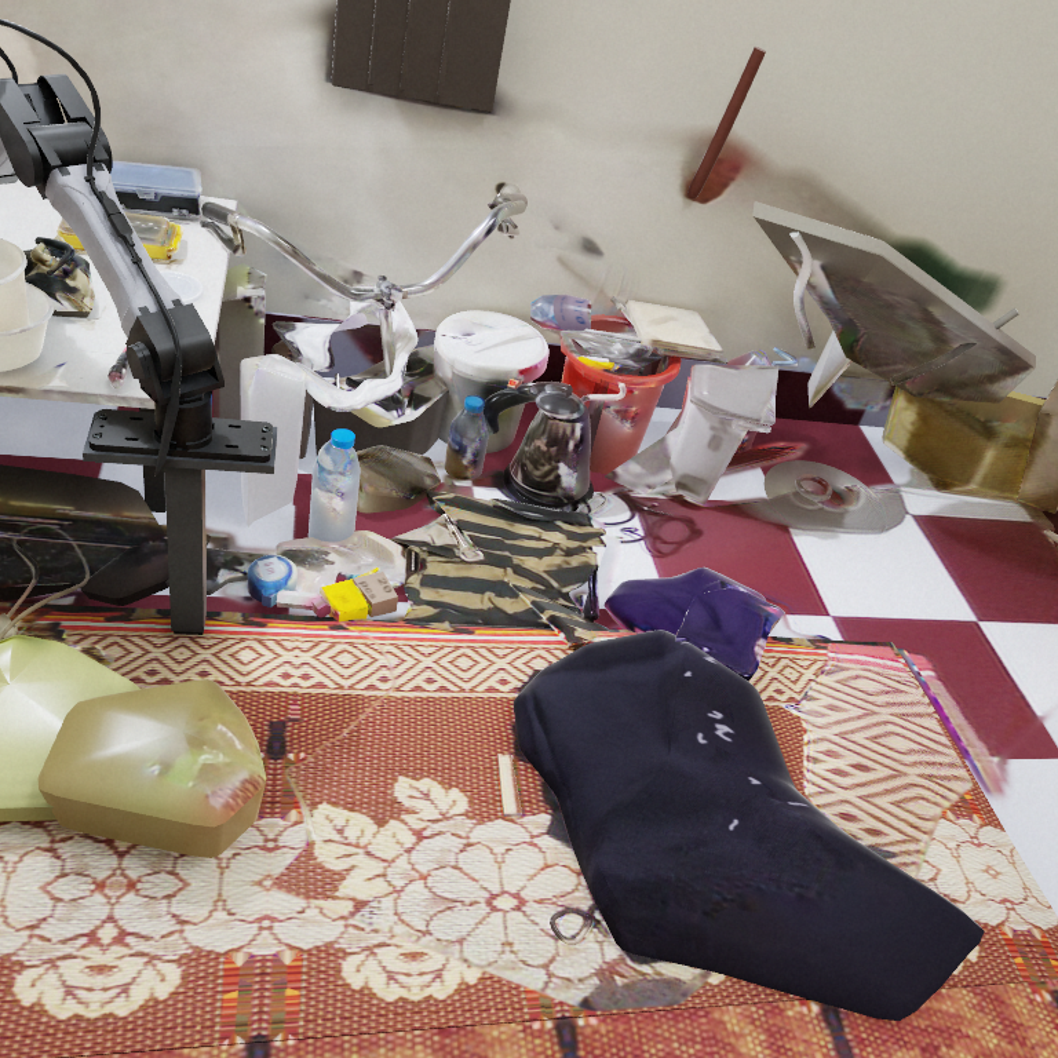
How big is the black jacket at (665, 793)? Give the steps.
Real size ≈ 60.7 cm
Endpoints: (546, 666), (876, 1019)
Apparent size = √((876 − 546)² + (1019 − 666)²) = 483 px
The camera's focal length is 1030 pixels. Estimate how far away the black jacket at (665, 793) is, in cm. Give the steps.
Depth = focal length × real size / apparent size = 1030 × 60.7 / 483 = 129.4 cm
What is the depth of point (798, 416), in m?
2.28
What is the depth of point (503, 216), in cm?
169.1
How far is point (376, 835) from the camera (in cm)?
125.0
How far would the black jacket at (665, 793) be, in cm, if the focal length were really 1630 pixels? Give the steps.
Depth = focal length × real size / apparent size = 1630 × 60.7 / 483 = 204.8 cm
